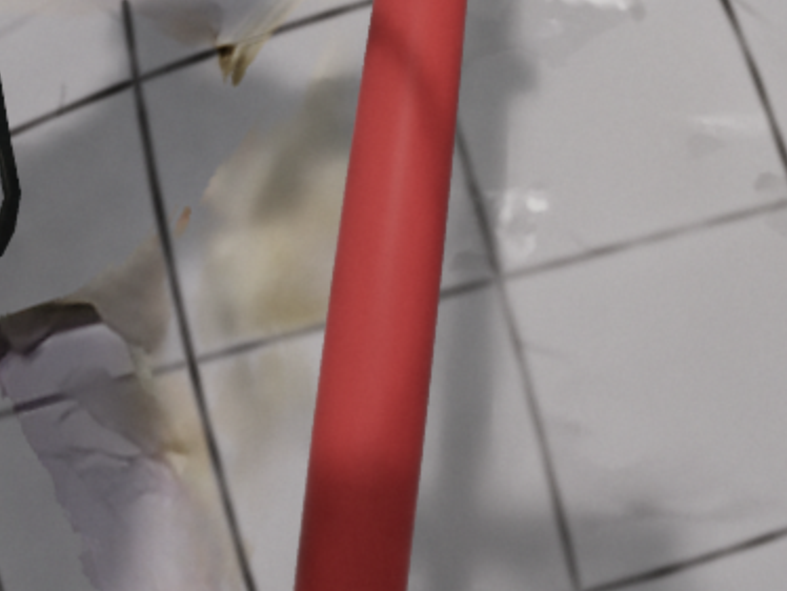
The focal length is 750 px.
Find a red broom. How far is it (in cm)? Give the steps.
Location: (367, 268)
Edge pixels: (322, 353), (431, 366)
Size in the image = sqrt((431 - 322)^2 + (366 - 353)^2) = 110 px
Real size ≈ 2.2 cm
Depth = focal length * real size / size in the image = 750 * 2.2 / 110 = 15.0 cm
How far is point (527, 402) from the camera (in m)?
0.326
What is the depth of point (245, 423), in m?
0.342
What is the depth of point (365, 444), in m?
0.138
